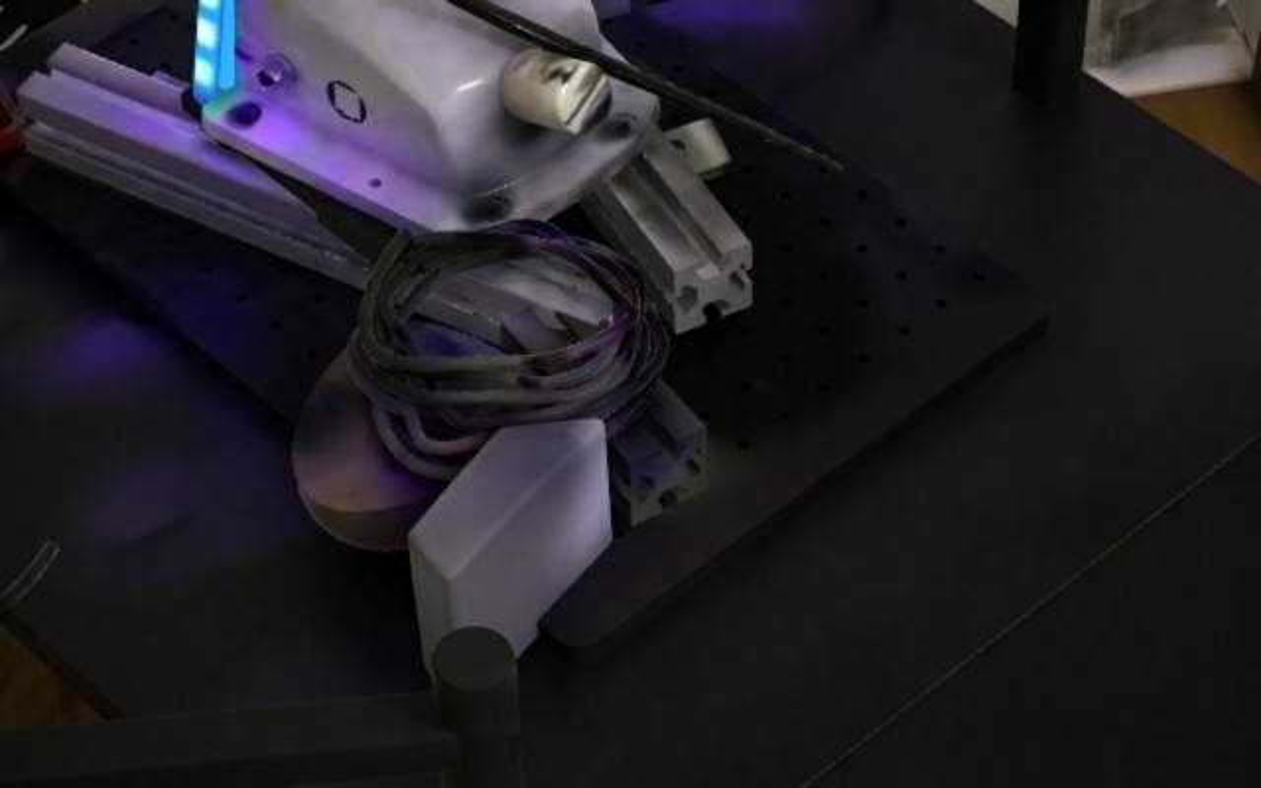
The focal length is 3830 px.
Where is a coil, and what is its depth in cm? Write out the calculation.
Pixel: (625, 288)
Endpoints: (350, 375), (651, 294)
Size in the image = √((651 − 350)² + (375 − 294)²) = 312 px
True size ≈ 13.5 cm
Distance from the camera = focal length × true size ÷ size in the image = 3830 × 13.5 ÷ 312 = 165.7 cm
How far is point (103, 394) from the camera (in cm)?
174.7
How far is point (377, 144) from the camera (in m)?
1.732
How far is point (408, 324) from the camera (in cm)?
169.0
